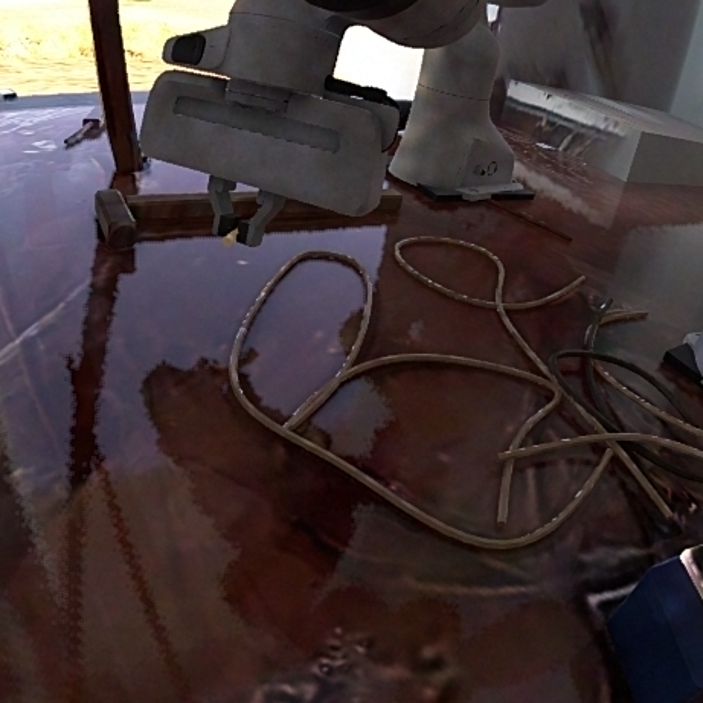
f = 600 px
[request] distance the hammer at pixel (186, 203) and point (192, 96)
Measure in inches.
[reply] 8.2 inches
[request] Depth reading at the blue electrical box at pixel (685, 659)? Measure in inches.
[reply] 8.5 inches
[request] From the camera, how far is point (385, 154)? Measure in inches.
[reply] 15.8 inches
[request] Estimate how far from the lens point (247, 125) is. Measure in inches.
[reply] 16.0 inches
[request] Say the depth of the hammer at pixel (186, 203). Measure in inches.
[reply] 24.0 inches
[request] Which is closer to the camera if you compare point (279, 40) and point (505, 308)?
[reply] point (279, 40)
[request] How far into the scene is point (403, 144), counting from the camera? Measure in inches.
[reply] 32.9 inches
[request] What distance is point (192, 96) from the camera at? Measure in inches.
[reply] 16.2 inches
